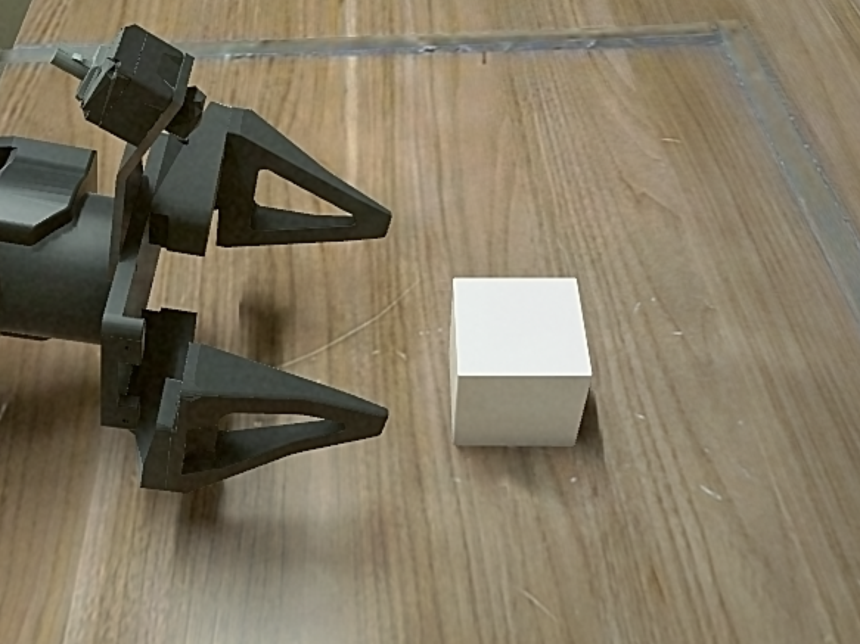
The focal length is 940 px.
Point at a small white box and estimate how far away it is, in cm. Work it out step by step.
Pixel: (515, 338)
Endpoints: (520, 278), (520, 446)
Size in the image = 446 − 278 = 168 px
True size ≈ 7.1 cm
Distance = focal length × true size / size in the image = 940 × 7.1 / 168 = 39.7 cm
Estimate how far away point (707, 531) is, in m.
0.37
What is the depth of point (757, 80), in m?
0.57
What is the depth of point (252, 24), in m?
0.62
